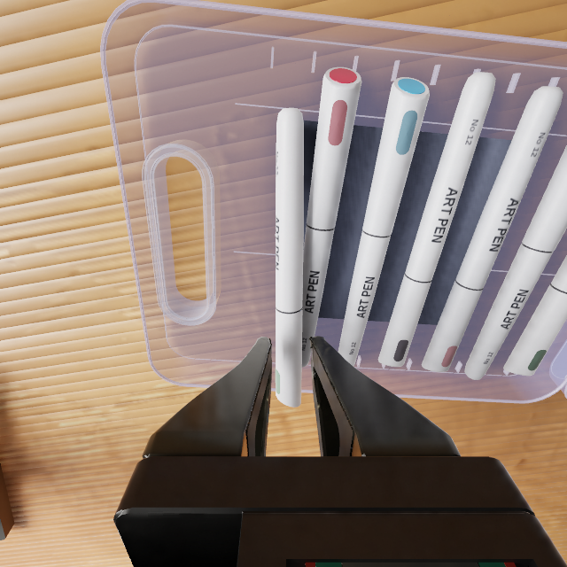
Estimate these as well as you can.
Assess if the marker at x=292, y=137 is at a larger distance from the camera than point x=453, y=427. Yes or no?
No.
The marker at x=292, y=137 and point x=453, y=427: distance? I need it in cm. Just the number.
20.8
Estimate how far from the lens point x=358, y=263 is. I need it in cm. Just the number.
14.1
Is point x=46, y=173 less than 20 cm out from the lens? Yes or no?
Yes.
